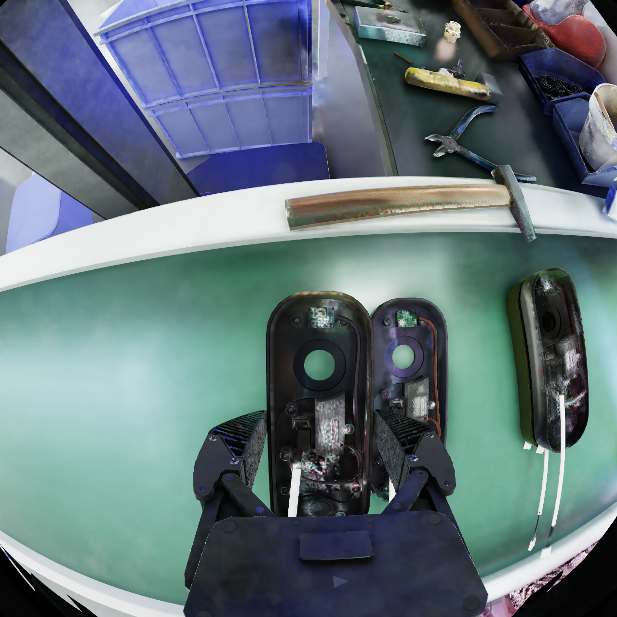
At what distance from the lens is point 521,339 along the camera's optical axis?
0.239m

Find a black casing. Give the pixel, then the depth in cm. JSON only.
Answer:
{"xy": [303, 460], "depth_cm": 19.4}

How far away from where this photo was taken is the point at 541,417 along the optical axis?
0.209 metres

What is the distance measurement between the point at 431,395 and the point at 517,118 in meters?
0.407

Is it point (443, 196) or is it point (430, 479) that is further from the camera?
point (443, 196)

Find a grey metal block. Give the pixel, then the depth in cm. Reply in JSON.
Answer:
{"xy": [389, 21], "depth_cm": 29.1}

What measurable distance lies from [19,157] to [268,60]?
2.399 feet

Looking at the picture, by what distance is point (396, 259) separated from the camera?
27.0 centimetres

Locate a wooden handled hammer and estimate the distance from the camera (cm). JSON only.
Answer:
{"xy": [429, 197], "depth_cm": 24.4}

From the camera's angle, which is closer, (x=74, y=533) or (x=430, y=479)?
(x=430, y=479)

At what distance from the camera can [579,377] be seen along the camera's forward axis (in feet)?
0.712

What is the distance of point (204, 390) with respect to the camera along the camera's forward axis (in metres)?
0.257

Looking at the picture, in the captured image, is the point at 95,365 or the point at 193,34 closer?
the point at 95,365

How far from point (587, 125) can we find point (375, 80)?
0.324 meters

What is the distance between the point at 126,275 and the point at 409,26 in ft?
1.716

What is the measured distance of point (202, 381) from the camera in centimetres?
25.8

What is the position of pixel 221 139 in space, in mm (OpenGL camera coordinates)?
(-341, 663, -1006)

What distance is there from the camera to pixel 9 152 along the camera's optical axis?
0.572 feet

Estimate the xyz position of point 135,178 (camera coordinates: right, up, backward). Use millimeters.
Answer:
(-243, 183, -344)

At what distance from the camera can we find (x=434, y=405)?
0.749ft
